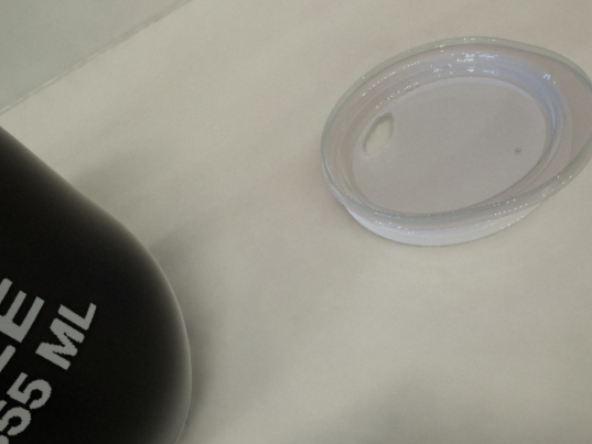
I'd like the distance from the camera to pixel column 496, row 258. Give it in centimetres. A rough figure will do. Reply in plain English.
Looking through the camera, pixel column 496, row 258 is about 16 cm away.

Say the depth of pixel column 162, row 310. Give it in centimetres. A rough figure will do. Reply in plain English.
Pixel column 162, row 310 appears at a camera distance of 14 cm.

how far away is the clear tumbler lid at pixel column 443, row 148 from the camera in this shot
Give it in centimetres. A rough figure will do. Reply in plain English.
Looking through the camera, the clear tumbler lid at pixel column 443, row 148 is about 18 cm away.

